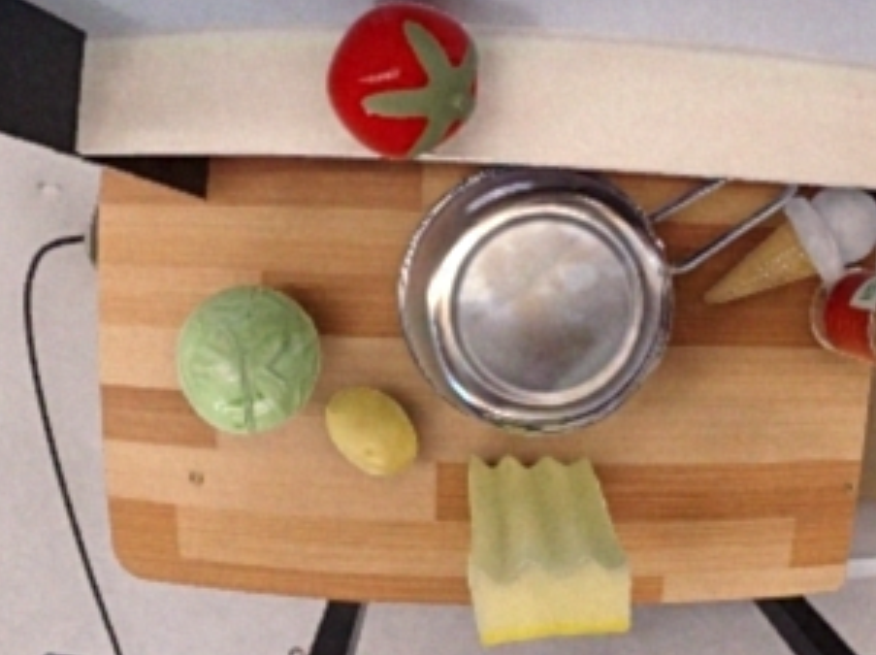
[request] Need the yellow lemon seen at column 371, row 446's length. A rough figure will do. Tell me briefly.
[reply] Around 4 centimeters long.
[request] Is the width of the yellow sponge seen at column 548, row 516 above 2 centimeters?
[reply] Yes
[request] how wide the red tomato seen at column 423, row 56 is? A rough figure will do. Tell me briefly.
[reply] Somewhere near 4 centimeters.
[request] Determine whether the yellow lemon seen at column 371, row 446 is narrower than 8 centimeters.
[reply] Yes
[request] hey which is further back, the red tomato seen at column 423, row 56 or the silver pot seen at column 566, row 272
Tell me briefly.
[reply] Farther: the silver pot
